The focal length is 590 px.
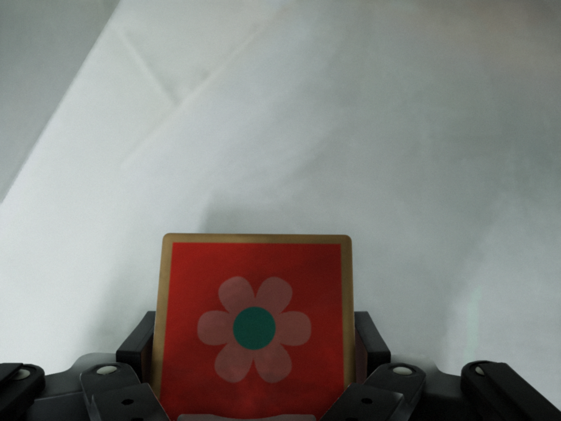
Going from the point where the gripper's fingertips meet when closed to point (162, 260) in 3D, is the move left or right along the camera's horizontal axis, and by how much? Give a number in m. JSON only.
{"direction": "left", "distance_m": 0.027}

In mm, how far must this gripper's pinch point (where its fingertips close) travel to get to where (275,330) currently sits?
37

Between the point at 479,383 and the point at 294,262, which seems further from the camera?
the point at 294,262

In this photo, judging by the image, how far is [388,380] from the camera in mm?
145

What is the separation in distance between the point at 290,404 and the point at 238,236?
0.164ft

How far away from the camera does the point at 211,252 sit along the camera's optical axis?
0.571 ft

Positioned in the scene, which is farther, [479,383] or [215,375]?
[215,375]

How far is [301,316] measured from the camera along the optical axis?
0.550ft

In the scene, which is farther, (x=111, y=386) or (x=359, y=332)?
(x=359, y=332)

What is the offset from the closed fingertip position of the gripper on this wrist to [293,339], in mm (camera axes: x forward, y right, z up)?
(-36, 11, 6)

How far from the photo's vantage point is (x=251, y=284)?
0.560 ft

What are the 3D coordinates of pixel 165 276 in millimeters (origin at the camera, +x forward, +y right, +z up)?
(171, -33, -19)

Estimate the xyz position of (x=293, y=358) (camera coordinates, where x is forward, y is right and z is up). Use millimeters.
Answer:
(163, 4, -41)

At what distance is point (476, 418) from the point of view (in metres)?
0.140

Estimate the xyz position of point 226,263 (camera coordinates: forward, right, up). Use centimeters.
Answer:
(17.3, -1.6, -1.6)

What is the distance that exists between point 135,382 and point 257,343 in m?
0.036

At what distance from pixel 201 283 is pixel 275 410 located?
41 millimetres

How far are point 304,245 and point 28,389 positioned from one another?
0.082 m

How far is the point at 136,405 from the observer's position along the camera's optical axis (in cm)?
12.3

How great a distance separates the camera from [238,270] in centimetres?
17.2

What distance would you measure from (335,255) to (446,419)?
0.054 m

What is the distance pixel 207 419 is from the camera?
126 mm

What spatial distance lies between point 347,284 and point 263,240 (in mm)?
28
